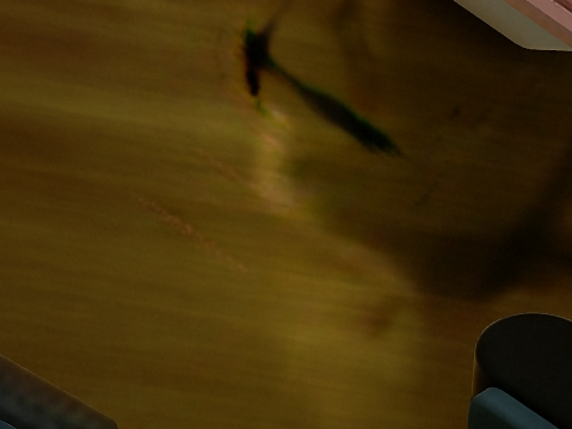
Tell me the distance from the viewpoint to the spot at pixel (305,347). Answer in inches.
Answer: About 12.1 inches from the camera.
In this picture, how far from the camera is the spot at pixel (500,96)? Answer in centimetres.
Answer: About 30.7 centimetres.
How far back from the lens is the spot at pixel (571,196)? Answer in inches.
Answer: The spot at pixel (571,196) sits about 12.2 inches away.
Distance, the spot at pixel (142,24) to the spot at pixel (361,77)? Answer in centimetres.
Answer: Just about 6.5 centimetres.
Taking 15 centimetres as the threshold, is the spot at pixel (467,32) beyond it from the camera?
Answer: yep
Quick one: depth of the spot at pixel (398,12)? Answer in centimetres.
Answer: About 30.4 centimetres from the camera.
